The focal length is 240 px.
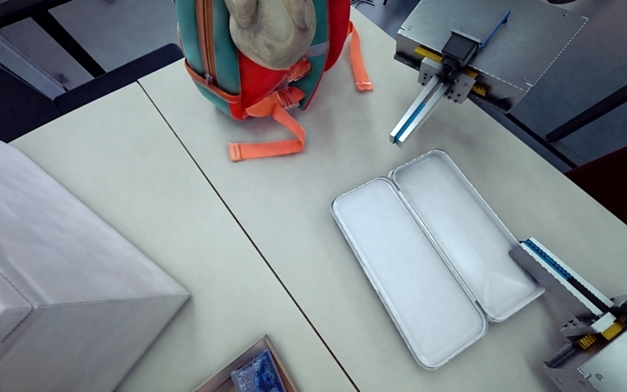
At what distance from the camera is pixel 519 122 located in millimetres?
1187

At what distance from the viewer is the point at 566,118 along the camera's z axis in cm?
133.1

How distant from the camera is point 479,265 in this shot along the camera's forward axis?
28.1 cm

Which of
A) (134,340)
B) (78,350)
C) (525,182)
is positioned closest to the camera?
(78,350)

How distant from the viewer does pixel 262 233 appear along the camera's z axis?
0.306 metres

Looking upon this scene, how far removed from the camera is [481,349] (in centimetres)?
26.6

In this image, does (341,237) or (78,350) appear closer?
(78,350)

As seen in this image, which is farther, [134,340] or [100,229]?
[100,229]

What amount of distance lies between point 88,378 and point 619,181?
752 mm

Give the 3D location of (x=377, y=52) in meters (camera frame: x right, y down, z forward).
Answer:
(0.113, -0.253, 0.420)

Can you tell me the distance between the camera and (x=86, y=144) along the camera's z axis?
1.133 feet

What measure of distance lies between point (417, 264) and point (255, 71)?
28.5cm

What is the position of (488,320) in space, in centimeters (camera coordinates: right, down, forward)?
(18.9, 13.4, 25.8)

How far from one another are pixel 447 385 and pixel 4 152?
22.58 inches

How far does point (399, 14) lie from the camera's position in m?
1.602

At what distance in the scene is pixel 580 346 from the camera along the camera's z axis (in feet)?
0.712

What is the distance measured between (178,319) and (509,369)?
1.216 feet
